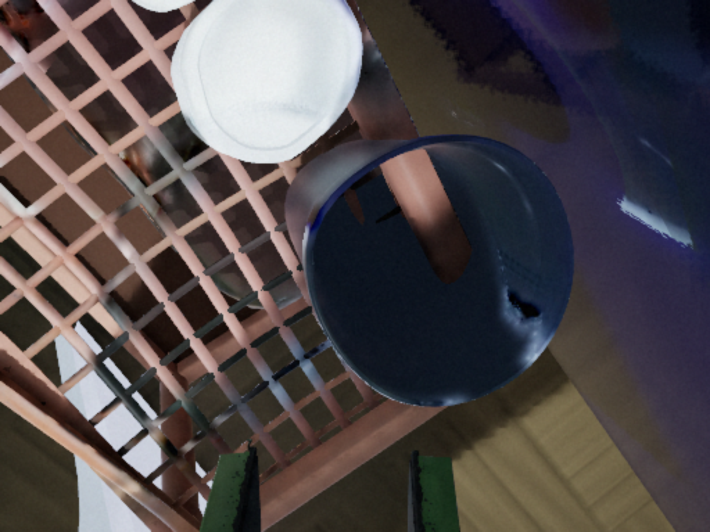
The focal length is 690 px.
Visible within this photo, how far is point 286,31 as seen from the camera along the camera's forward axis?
8.95 inches

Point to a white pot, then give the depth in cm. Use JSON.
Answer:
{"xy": [305, 51], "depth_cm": 23.1}

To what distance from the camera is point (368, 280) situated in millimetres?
299

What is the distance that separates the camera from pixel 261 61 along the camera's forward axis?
0.228m

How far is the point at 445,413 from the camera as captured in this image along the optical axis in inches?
29.12

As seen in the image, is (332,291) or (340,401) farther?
(340,401)

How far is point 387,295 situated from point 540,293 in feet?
0.244

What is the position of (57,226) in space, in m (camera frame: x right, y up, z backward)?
(-0.177, 0.023, -0.412)

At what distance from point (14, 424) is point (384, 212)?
483 mm

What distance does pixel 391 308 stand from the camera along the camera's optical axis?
29.9 centimetres

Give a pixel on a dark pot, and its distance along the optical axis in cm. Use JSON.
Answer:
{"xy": [376, 327], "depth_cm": 28.2}

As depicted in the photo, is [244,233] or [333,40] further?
[244,233]

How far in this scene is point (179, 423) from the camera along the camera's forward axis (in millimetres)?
396

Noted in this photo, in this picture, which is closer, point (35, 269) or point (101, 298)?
point (101, 298)

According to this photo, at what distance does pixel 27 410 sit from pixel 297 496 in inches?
4.60

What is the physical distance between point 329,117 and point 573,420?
65.0cm

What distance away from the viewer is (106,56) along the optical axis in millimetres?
263

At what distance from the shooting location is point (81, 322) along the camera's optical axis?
0.602 metres

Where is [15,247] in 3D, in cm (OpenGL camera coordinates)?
(-27.7, 1.5, -56.7)
